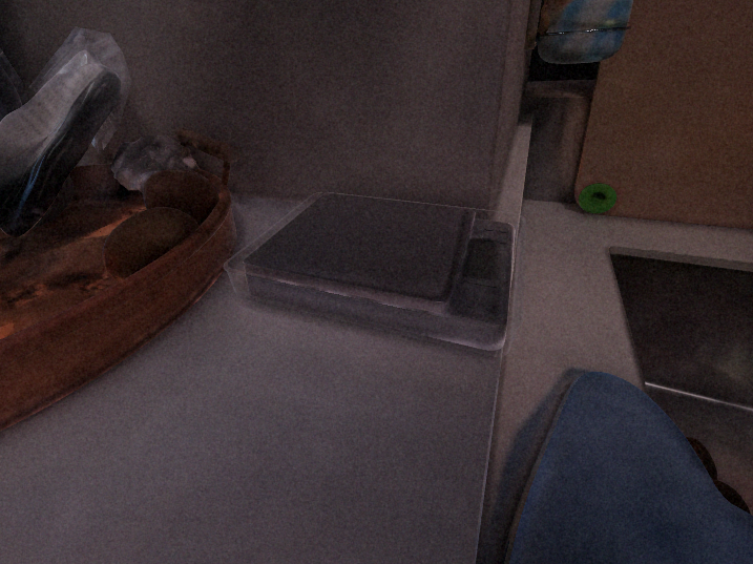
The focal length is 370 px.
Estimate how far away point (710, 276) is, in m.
0.452
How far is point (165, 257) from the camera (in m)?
0.171
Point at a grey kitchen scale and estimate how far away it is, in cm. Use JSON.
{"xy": [315, 272], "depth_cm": 17.4}
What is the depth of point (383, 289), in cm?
15.9
